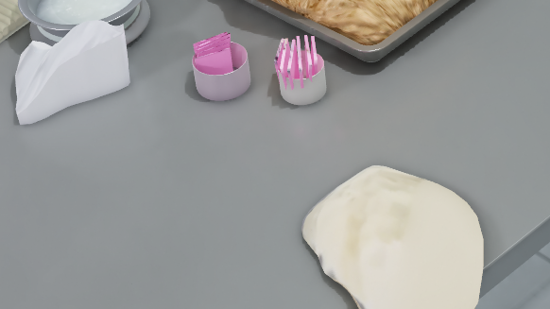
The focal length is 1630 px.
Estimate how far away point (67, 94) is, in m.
2.198
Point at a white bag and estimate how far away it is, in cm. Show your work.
Location: (40, 72)
Edge pixels: (16, 88), (126, 47)
Size in pixels = sqrt((126 - 16)**2 + (88 - 47)**2) = 117 px
True size ~ 16.4 cm
Distance = focal length * true size / size in pixels = 1630 * 16.4 / 117 = 228.5 cm
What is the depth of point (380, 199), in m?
1.975
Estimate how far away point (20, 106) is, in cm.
218.8
